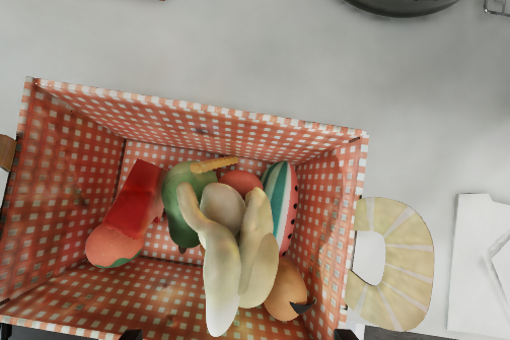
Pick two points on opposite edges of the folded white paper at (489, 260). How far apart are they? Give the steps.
Actual span ≈ 15.7 cm
Edge pixels: (482, 334), (495, 202)
Apparent span = √((495 − 482)² + (334 − 202)²) = 133 px
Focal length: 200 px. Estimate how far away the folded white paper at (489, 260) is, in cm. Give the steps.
Depth = focal length × actual span / apparent span = 200 × 15.7 / 133 = 23.6 cm
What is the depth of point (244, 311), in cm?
17.9
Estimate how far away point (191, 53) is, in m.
0.257
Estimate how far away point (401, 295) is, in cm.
11.9
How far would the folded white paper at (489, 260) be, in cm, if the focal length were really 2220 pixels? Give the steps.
Depth = focal length × actual span / apparent span = 2220 × 15.7 / 133 = 262.1 cm
